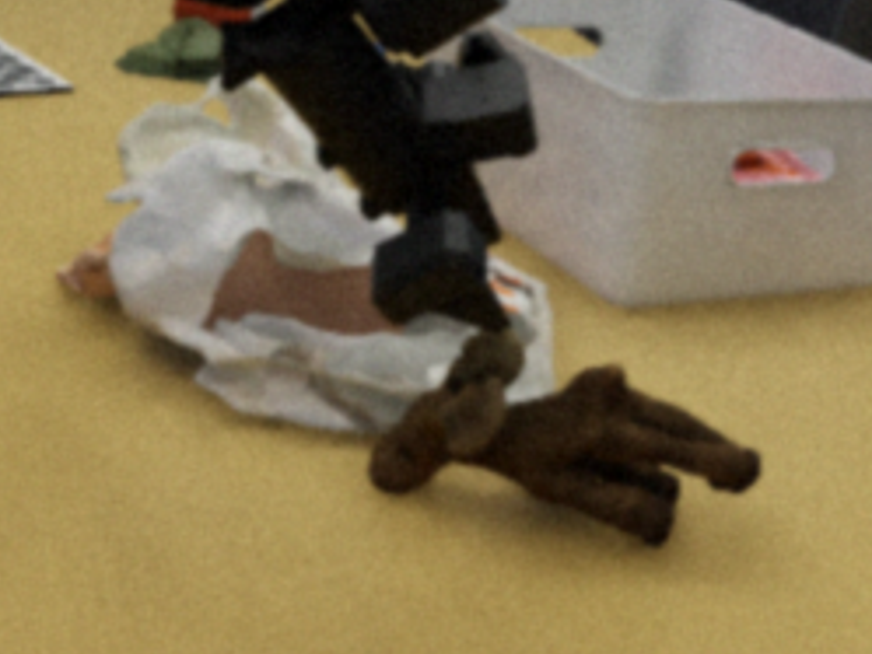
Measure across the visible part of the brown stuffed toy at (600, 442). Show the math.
Actual span ≈ 21.1 cm
Edges: (413, 404), (759, 475)
Span in pixels = √((759 - 413)² + (475 - 404)²) = 353 px
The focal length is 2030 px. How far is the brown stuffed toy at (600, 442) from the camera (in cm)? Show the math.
Depth = focal length × actual span / span in pixels = 2030 × 21.1 / 353 = 121.3 cm
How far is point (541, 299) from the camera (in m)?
1.512
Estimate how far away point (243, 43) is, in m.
1.052
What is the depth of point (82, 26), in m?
2.144
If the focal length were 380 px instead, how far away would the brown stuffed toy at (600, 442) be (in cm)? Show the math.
Depth = focal length × actual span / span in pixels = 380 × 21.1 / 353 = 22.7 cm
